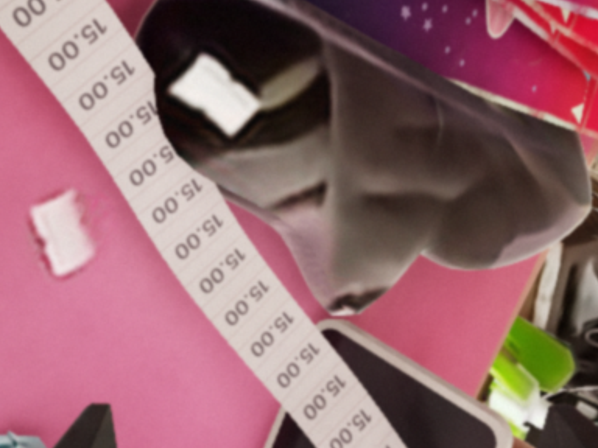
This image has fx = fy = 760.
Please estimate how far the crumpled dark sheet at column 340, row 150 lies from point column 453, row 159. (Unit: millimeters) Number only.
51
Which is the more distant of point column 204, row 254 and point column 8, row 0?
point column 204, row 254
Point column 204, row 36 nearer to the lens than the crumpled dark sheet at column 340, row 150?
yes
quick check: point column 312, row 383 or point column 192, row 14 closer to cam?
point column 192, row 14
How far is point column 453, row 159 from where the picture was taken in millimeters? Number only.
245
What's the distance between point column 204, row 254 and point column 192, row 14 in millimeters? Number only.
63
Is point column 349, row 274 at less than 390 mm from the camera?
yes
